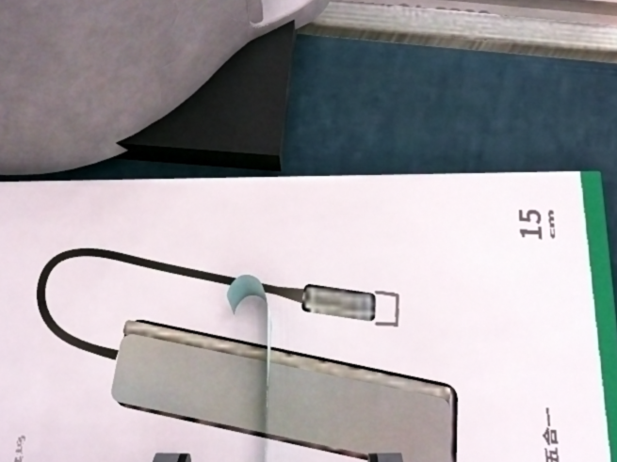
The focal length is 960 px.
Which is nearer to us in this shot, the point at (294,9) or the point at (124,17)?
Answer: the point at (124,17)
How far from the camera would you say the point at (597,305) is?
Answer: 25.7 centimetres
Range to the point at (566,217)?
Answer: 26.6 centimetres
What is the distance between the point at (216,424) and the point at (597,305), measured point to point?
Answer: 10.7 centimetres
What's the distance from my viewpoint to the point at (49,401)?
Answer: 25.1 centimetres
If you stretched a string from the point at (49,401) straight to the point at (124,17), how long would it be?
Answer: 10.2 centimetres
